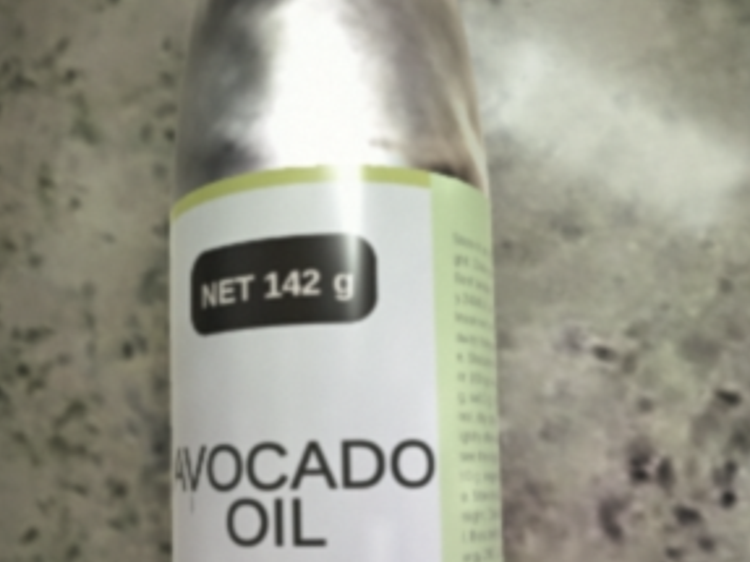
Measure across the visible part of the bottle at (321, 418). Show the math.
True size ≈ 4.8 cm
Edge pixels: (173, 421), (498, 416)
Size in the image = √((498 − 173)² + (421 − 416)²) = 325 px
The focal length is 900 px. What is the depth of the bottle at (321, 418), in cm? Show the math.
Depth = focal length × true size ÷ size in the image = 900 × 4.8 ÷ 325 = 13.3 cm
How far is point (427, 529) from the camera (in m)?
0.121
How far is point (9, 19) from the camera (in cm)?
19.0
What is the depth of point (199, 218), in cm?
13.1
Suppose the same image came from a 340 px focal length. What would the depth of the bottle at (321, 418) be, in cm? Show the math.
Depth = focal length × true size ÷ size in the image = 340 × 4.8 ÷ 325 = 5.0 cm
